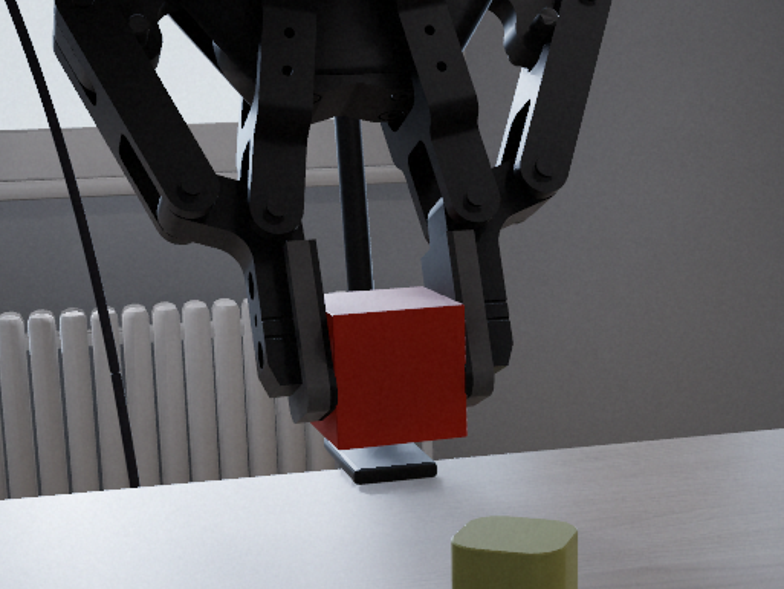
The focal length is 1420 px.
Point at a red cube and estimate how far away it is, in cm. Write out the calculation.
Position in the image: (390, 341)
Endpoints: (335, 370), (464, 365)
Span in the image = sqrt((464 - 335)**2 + (370 - 365)**2) = 129 px
Real span ~ 2.9 cm
Depth = focal length * real span / span in the image = 1420 * 2.9 / 129 = 31.9 cm
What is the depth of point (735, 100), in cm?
219.2
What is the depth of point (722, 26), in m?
2.164
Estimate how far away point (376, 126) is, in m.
2.046
